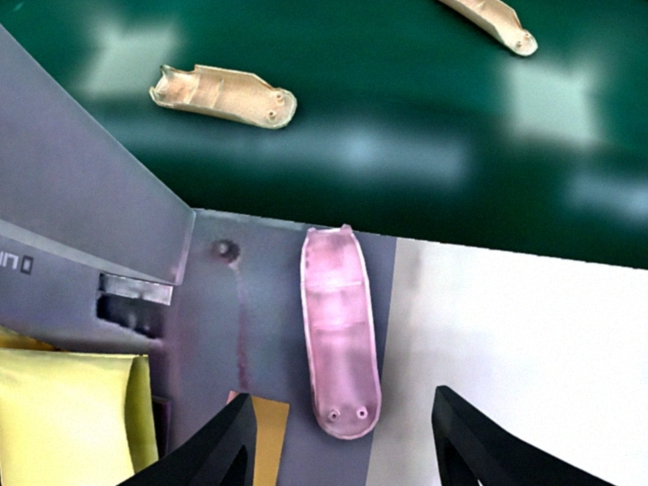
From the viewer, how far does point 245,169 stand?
207mm

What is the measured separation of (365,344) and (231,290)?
6.6cm

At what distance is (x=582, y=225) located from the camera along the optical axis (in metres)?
0.193

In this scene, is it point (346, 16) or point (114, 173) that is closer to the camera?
point (114, 173)

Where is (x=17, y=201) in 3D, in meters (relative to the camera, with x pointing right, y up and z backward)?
(-0.075, 0.010, -0.074)

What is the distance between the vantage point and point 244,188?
20.5cm

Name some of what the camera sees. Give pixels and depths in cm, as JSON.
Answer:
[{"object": "grey metal beam", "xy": [51, 159], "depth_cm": 8.4}, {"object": "pink elongated plastic shell", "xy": [342, 328], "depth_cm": 17.0}]

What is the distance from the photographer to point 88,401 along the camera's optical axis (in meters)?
0.136

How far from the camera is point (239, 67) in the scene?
0.736ft

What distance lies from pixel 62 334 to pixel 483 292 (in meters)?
0.220

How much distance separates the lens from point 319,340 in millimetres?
168

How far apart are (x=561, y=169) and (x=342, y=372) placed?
6.76 inches

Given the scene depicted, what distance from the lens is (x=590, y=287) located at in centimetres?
17.1

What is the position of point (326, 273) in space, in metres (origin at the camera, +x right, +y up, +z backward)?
(0.001, -0.014, -0.176)

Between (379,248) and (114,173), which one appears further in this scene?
(379,248)

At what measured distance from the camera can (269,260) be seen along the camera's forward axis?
0.593 ft

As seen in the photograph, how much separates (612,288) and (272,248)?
0.597ft

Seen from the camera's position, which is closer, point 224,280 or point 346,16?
point 224,280
